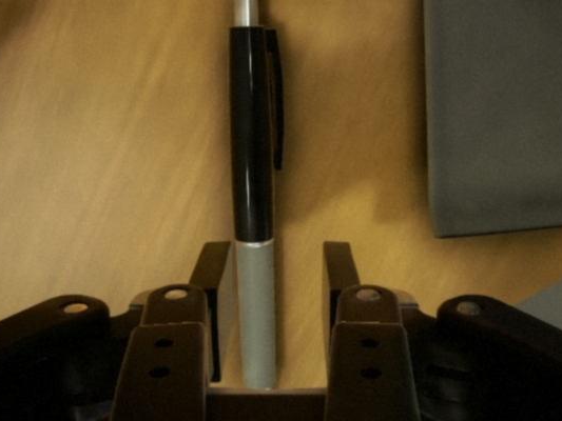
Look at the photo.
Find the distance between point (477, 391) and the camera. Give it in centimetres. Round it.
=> Approximately 12 cm.
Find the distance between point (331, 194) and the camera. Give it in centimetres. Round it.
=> Approximately 22 cm.
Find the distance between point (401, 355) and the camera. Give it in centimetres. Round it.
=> Approximately 10 cm.
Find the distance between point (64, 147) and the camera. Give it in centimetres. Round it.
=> Approximately 21 cm.
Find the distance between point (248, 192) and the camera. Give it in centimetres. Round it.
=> Approximately 20 cm.
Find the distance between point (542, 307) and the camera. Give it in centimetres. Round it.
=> Approximately 23 cm.
